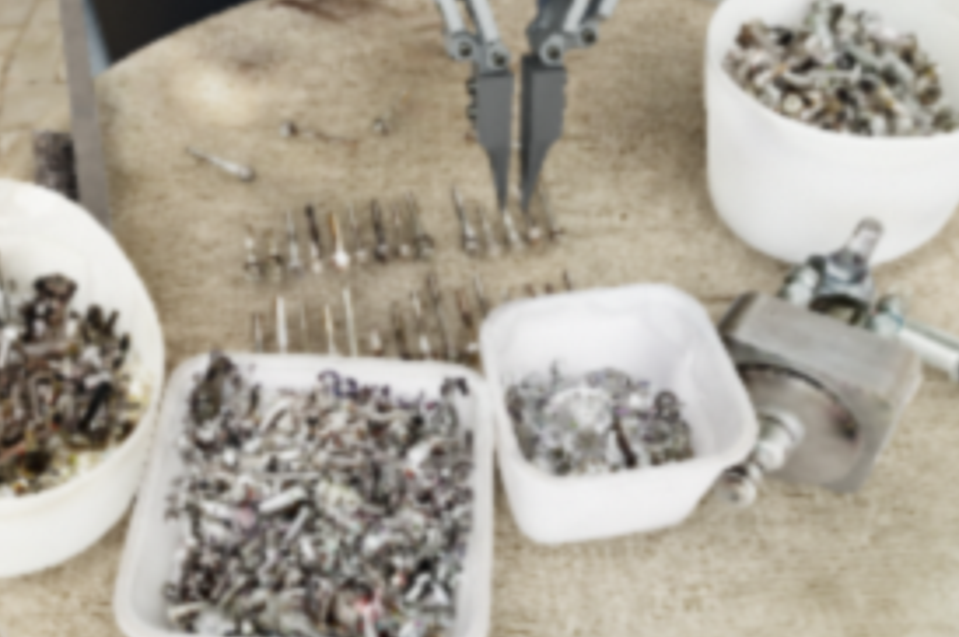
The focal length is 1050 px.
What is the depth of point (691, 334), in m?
0.458
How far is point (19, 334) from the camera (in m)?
0.488
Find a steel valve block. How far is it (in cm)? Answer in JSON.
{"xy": [799, 369], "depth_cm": 43.4}
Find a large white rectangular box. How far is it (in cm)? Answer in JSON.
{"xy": [131, 607], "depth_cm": 40.9}
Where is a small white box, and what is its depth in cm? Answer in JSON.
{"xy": [677, 344], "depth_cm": 47.1}
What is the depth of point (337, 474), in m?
0.452
